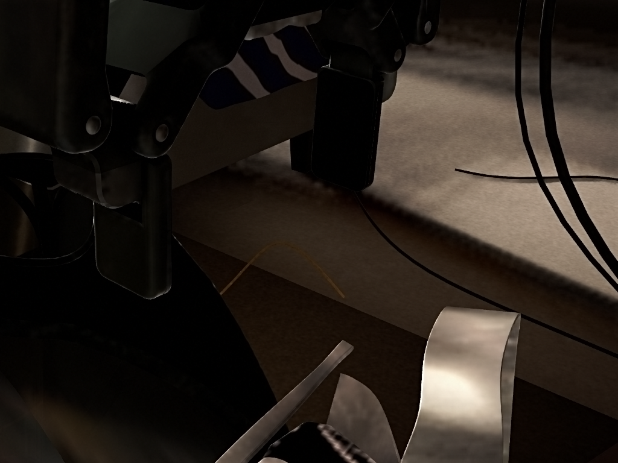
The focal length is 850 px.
Operator: Say the depth of the surface at [416, 228]. Round it.
Robot: roughly 186 cm
Operator: Say the depth of the surface at [385, 365]. Round it.
Robot: roughly 138 cm
Operator: Say the depth of the surface at [311, 283]. Round it.
Robot: roughly 161 cm
Operator: Say the depth of the surface at [355, 179]. Round it.
Robot: roughly 28 cm
Operator: Say the depth of the surface at [316, 249]. Round it.
Robot: roughly 174 cm
Operator: Say the depth of the surface at [332, 224]. Round it.
Robot: roughly 185 cm
Operator: What's the z-distance of the surface at [236, 146] from the camera? Round it.
Robot: roughly 179 cm
Operator: What's the spatial distance between the surface at [355, 179] and the surface at [332, 224]? Round it.
Robot: roughly 157 cm
